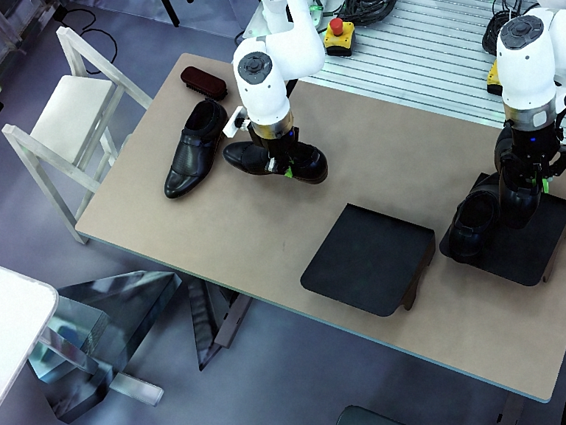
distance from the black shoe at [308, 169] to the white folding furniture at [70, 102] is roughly 1.10 meters
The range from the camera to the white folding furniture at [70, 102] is 2.49 meters.
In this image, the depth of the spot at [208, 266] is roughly 1.81 meters.
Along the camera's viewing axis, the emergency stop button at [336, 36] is 2.16 meters out.
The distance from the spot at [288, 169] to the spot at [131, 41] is 2.02 meters.
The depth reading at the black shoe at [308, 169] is 1.72 meters.
